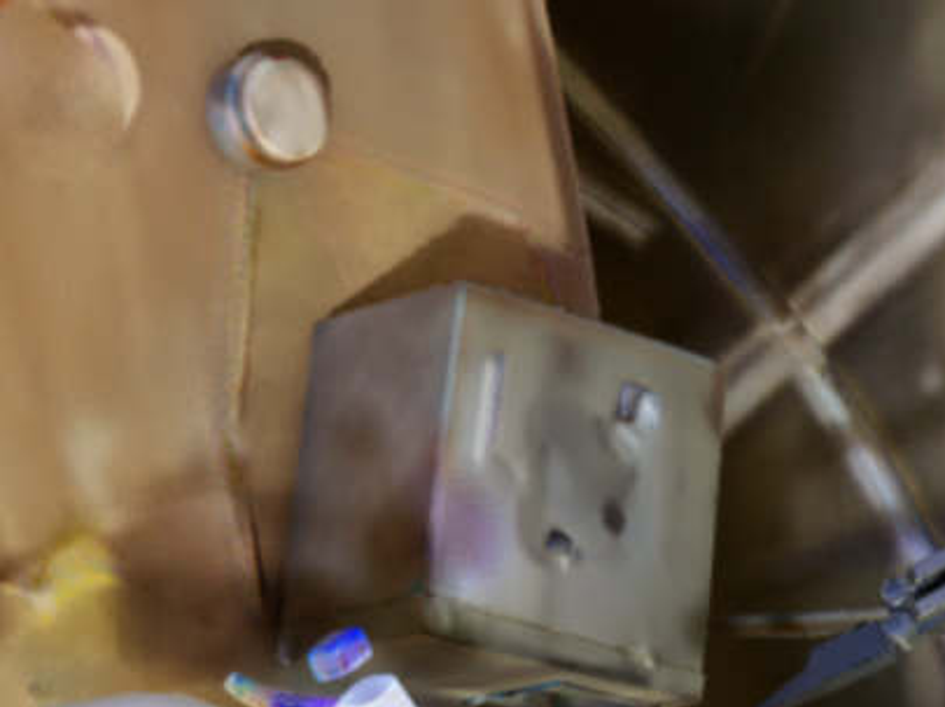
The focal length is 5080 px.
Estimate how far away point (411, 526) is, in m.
1.968
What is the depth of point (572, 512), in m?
2.012
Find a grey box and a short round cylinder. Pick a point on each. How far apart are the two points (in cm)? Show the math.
Grey box: at (586, 442), depth: about 202.2 cm
Short round cylinder: at (262, 89), depth: about 202.6 cm
Gap in the image plane: about 19.1 cm
Depth gap = 202.6 - 202.2 = 0.4 cm
Straight-line distance = sqrt(gap in the image plane^2 + depth gap^2) = sqrt(19.1^2 + 0.4^2) = 19.1 cm
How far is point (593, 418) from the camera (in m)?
2.027
